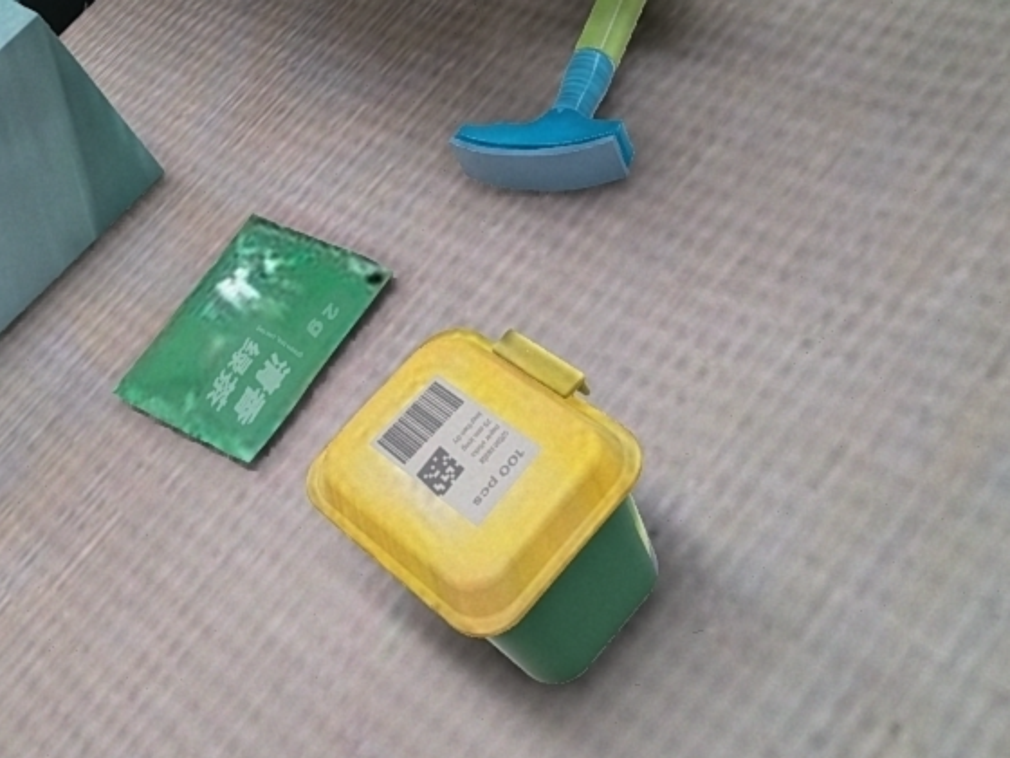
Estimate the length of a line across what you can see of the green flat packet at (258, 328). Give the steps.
True span ≈ 10.0 cm
Endpoints: (179, 429), (326, 242)
Span in pixels = √((326 − 179)² + (429 − 242)²) = 238 px
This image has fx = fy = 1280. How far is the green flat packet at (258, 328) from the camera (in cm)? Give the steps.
Distance from the camera = focal length × true span / span in pixels = 1280 × 10.0 / 238 = 53.8 cm
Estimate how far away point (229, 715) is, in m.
0.437
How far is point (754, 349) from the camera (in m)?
0.434
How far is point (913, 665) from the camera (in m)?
0.358
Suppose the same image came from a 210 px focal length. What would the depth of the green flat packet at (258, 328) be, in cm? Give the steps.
Distance from the camera = focal length × true span / span in pixels = 210 × 10.0 / 238 = 8.8 cm
